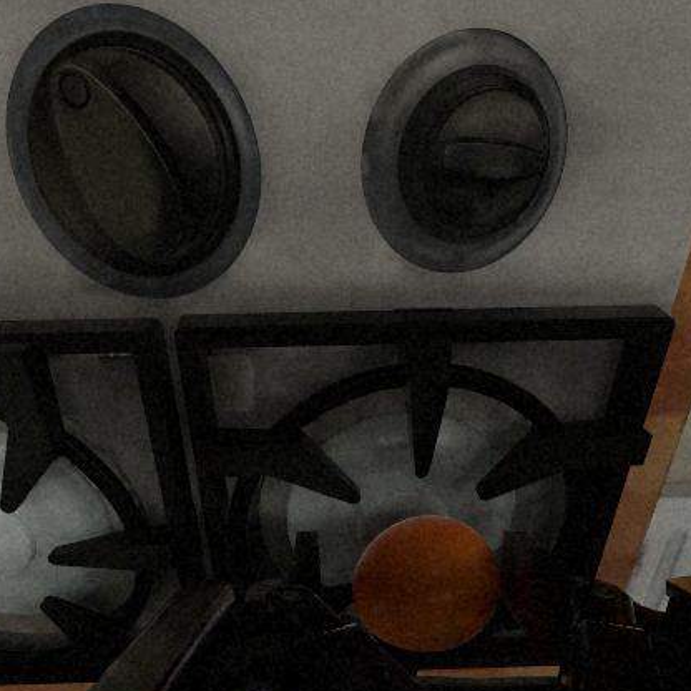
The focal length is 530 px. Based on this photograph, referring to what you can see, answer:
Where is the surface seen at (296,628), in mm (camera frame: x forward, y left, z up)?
(93, 10, -57)

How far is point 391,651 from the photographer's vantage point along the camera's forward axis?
6.78 inches

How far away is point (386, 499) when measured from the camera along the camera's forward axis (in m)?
0.165

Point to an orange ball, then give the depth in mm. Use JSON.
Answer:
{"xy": [447, 575], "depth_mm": 132}

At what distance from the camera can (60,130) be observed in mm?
124

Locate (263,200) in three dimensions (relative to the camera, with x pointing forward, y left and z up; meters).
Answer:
(0.153, 0.022, 0.030)

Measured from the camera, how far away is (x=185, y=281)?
0.152 meters

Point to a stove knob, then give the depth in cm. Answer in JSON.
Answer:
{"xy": [459, 145], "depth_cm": 13.0}

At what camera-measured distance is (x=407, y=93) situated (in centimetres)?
14.7

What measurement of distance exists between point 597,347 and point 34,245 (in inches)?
6.29

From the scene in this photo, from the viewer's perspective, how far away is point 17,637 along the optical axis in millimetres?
181

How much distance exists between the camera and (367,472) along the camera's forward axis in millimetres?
165

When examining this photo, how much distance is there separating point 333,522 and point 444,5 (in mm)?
134

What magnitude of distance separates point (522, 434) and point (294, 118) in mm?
108

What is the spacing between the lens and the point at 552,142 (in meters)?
0.152
